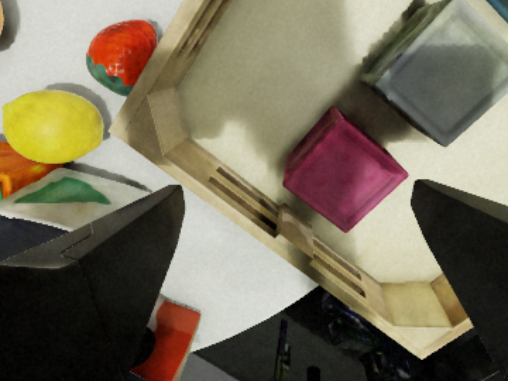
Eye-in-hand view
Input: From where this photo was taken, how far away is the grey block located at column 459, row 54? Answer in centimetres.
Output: roughly 15.6 cm
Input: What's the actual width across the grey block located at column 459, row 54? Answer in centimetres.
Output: roughly 7.4 cm
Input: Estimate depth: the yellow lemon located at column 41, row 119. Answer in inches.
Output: roughly 8.0 in
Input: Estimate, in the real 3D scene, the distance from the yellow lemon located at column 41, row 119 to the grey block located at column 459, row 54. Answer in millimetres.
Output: roughly 250 mm
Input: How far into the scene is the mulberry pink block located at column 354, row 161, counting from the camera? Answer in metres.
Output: roughly 0.184 m
